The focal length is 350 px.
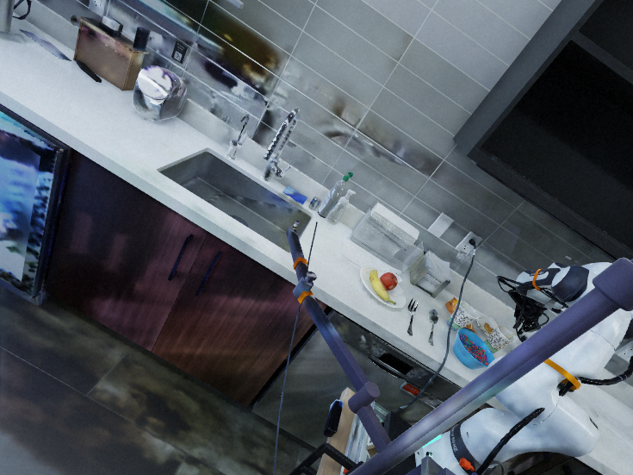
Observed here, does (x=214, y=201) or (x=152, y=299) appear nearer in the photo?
(x=152, y=299)

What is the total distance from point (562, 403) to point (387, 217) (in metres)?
0.973

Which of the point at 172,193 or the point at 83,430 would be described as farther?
the point at 83,430

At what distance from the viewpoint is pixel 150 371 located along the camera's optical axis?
5.246ft

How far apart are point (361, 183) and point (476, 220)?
56.4 cm

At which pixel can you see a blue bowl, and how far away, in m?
[463,359], 1.318 m

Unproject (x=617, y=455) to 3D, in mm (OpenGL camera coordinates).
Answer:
(1244, -899, -1418)

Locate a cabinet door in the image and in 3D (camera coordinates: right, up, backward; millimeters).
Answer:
(143, 256), at (-656, -72, -1342)

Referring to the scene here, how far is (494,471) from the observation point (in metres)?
1.465

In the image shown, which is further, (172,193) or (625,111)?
(625,111)

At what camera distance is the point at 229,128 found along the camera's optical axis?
1.660 m

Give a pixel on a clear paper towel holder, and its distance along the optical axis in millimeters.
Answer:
(405, 251), 1621 millimeters

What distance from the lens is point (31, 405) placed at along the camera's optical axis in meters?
1.288

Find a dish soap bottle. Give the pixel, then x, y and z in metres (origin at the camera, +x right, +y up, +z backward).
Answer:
[325,207], at (0.041, 0.141, -1.641)

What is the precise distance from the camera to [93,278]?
1445mm

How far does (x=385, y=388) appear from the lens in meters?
1.370

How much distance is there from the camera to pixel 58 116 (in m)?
1.206

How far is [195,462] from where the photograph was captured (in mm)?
1412

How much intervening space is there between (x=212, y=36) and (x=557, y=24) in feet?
4.256

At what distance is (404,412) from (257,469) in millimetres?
685

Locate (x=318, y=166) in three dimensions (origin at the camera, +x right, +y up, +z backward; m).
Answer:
(0.009, 0.335, -1.670)
